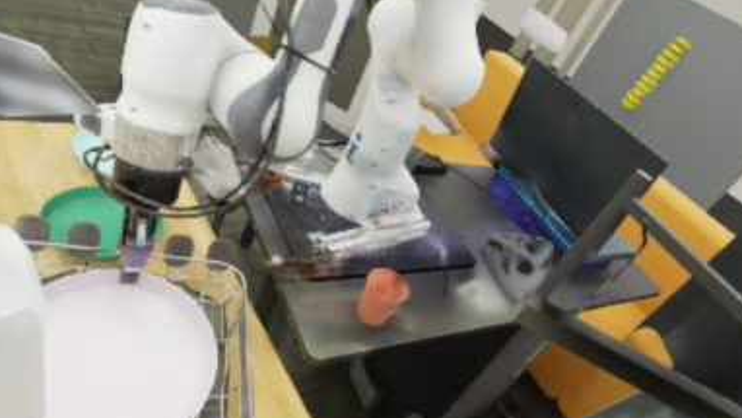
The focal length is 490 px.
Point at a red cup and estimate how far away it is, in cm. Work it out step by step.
Pixel: (393, 286)
Endpoints: (359, 314), (399, 274)
Span in the image = sqrt((399 - 359)**2 + (314 - 274)**2) = 57 px
Physical span ~ 10.2 cm
Depth = focal length * physical span / span in the image = 490 * 10.2 / 57 = 87.7 cm
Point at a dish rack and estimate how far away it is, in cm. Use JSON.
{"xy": [181, 255], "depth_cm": 73.8}
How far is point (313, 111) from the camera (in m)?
0.524
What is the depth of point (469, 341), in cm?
132.4
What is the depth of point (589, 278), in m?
1.353
